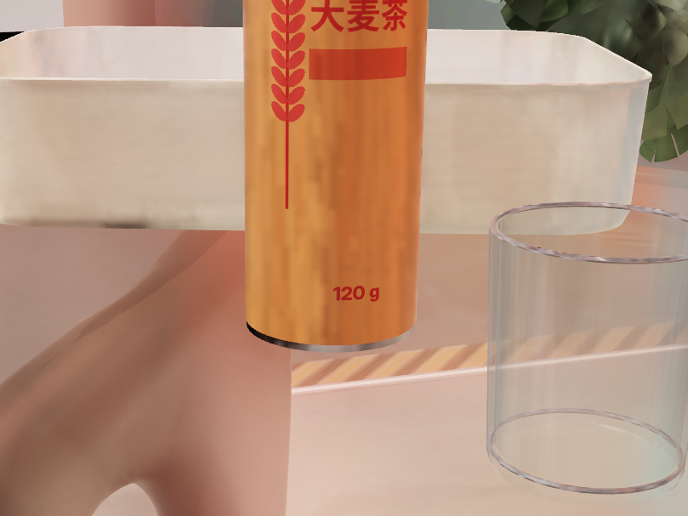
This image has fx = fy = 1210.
In this image, which is closer: the empty glass at (575,343) or the white container at (108,166)?
Options: the empty glass | the white container
the empty glass
Please identify which of the spot at pixel (380,95) and the spot at pixel (602,87) is nearest the camera.
Options: the spot at pixel (380,95) | the spot at pixel (602,87)
the spot at pixel (380,95)
Find the real distance, not the image one, between the spot at pixel (36,53) and the empty glass at (575,343).
Options: 0.541 metres | 0.243 metres | 0.363 metres
0.541 metres
Quick one: the spot at pixel (36,53) or the orange tea caddy at (329,15), which is farther out from the camera?
Options: the spot at pixel (36,53) | the orange tea caddy at (329,15)
the spot at pixel (36,53)
Between the spot at pixel (44,114) and the spot at pixel (380,308), what's closest to the camera?
Options: the spot at pixel (44,114) | the spot at pixel (380,308)
the spot at pixel (380,308)
Find how much deeper the spot at pixel (546,104) is than the spot at pixel (395,25) in this image.
Options: 0.327 metres | 0.033 metres | 0.071 metres | 0.152 metres
0.152 metres
